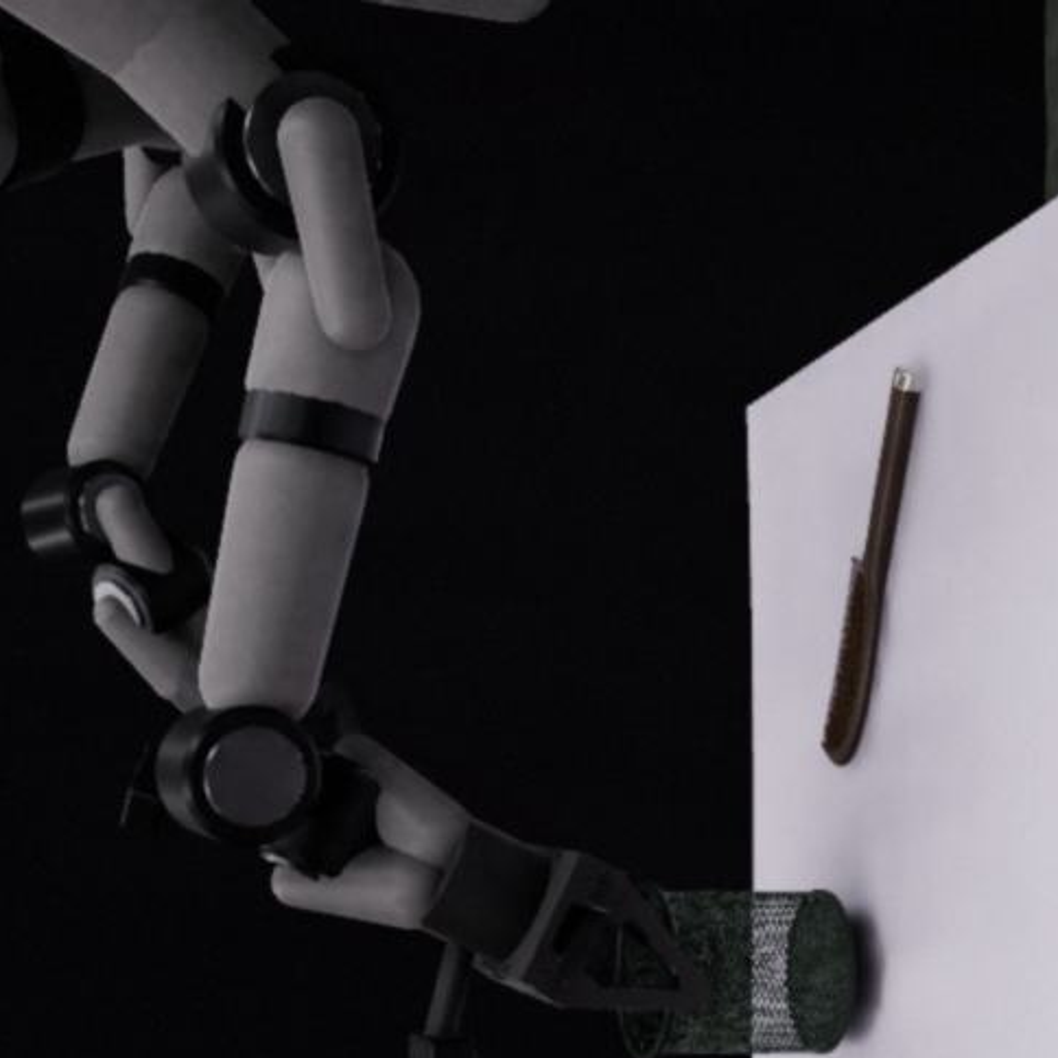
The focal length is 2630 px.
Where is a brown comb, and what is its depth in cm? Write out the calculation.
Position in the image: (895, 471)
Edges: (838, 766), (904, 365)
Size in pixels = √((904 - 838)² + (766 - 365)²) = 406 px
Physical size ≈ 21.3 cm
Depth = focal length · physical size / size in pixels = 2630 · 21.3 / 406 = 138.0 cm
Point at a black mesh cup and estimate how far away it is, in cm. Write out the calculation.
Position in the image: (829, 1013)
Edges: (735, 1053), (742, 892)
Size in pixels = √((742 - 735)² + (1053 - 892)²) = 161 px
Physical size ≈ 8.2 cm
Depth = focal length · physical size / size in pixels = 2630 · 8.2 / 161 = 134.0 cm
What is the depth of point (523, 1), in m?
1.447
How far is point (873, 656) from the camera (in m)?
1.341
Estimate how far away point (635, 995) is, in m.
1.254
